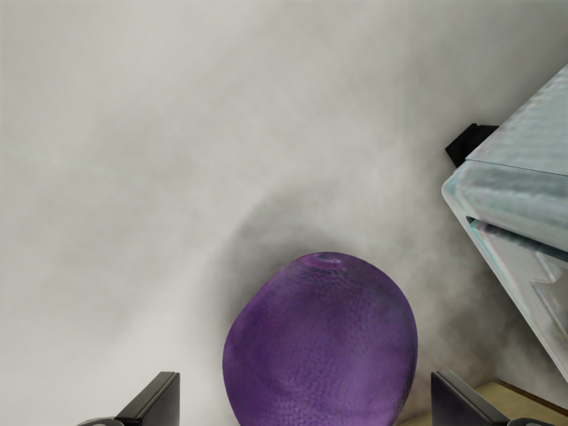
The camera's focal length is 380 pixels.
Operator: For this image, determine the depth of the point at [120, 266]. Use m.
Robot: 0.157 meters.
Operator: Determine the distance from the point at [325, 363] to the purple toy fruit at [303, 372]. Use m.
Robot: 0.008 meters.
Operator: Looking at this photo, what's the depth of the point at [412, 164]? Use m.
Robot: 0.181 meters.
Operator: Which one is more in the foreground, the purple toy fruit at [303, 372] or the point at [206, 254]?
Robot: The purple toy fruit at [303, 372].
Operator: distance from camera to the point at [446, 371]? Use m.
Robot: 0.130 meters.
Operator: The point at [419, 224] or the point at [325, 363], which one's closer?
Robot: The point at [325, 363].
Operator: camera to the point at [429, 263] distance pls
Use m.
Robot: 0.198 meters.
